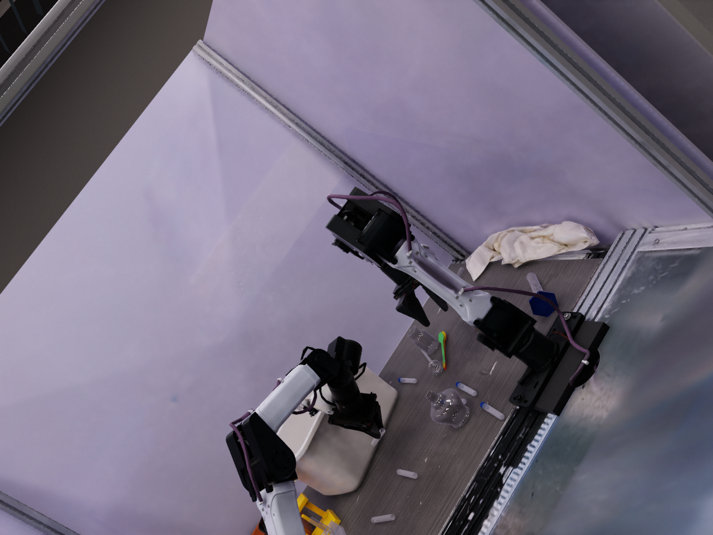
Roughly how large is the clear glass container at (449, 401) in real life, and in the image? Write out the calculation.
True span ≈ 7.7 cm
Edges: (430, 410), (467, 406)
Apparent span = √((467 - 430)² + (410 - 406)²) = 37 px
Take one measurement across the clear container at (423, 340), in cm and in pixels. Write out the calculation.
True span ≈ 8.3 cm
Edges: (409, 330), (436, 349)
Apparent span = √((436 - 409)² + (349 - 330)²) = 33 px
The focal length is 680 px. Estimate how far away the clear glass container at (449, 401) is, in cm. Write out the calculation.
Distance = focal length × true span / apparent span = 680 × 7.7 / 37 = 141.5 cm
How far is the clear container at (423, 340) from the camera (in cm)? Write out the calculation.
Distance = focal length × true span / apparent span = 680 × 8.3 / 33 = 171.0 cm
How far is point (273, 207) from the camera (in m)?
1.90
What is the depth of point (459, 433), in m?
1.38
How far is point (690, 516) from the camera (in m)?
0.82
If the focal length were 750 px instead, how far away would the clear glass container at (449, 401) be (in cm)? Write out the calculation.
Distance = focal length × true span / apparent span = 750 × 7.7 / 37 = 156.1 cm
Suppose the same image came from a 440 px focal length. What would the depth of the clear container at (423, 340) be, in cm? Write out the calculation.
Distance = focal length × true span / apparent span = 440 × 8.3 / 33 = 110.7 cm
